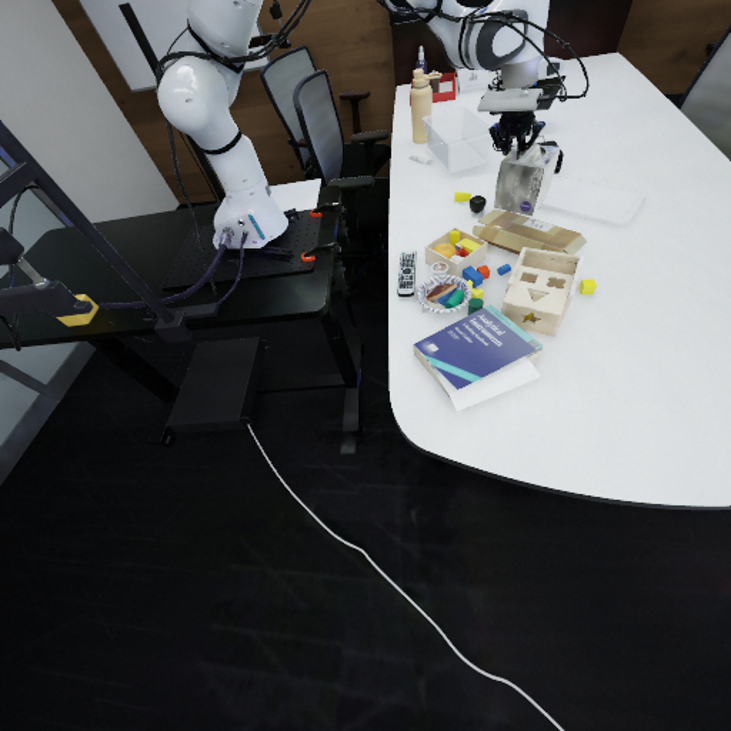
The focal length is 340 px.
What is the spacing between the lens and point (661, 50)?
6.157 feet

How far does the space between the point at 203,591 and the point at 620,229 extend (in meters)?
1.937

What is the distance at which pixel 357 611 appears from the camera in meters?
1.196

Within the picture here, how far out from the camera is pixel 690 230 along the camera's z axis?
98.5 centimetres

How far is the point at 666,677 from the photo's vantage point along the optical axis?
3.234ft

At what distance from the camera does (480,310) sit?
2.884 feet

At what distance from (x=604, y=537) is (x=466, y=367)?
0.977m

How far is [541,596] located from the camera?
3.737 ft

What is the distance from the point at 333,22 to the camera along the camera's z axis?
196.2 centimetres

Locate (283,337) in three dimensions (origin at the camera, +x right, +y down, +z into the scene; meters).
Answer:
(-0.497, -0.169, 2.045)

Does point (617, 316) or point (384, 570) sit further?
point (384, 570)

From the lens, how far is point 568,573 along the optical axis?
116.3 cm

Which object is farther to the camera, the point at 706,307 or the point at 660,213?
the point at 660,213

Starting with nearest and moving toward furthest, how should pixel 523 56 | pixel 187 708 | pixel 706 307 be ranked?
pixel 523 56, pixel 706 307, pixel 187 708

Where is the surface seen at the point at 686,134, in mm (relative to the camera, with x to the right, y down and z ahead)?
(1215, -874, 1280)

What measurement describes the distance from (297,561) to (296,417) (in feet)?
2.095

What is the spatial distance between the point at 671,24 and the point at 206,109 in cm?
259.9
